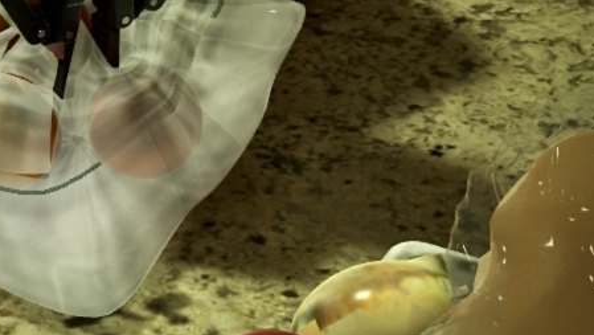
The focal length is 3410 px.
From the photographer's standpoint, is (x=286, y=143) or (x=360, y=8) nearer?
(x=286, y=143)

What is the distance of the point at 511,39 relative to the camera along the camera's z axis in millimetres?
1964

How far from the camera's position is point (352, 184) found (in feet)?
6.008

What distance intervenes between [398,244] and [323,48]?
0.233 metres

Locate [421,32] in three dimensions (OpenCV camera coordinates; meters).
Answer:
(0.072, -0.078, 1.966)

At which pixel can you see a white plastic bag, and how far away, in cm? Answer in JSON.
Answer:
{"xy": [35, 227], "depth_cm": 173.6}

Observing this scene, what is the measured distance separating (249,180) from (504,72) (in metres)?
0.187

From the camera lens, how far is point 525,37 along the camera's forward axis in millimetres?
1966

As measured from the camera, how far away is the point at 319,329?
160.1 centimetres

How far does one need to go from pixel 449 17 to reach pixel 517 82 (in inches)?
3.04

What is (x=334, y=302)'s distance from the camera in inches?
62.99

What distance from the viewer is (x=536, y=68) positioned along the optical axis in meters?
1.939

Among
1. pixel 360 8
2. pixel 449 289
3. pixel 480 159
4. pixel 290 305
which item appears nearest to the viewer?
pixel 449 289

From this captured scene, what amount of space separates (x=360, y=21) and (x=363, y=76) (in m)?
0.059

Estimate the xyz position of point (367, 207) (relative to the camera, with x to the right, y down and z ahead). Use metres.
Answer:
(0.037, 0.021, 1.814)

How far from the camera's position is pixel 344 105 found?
6.223ft

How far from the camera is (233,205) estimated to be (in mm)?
1809
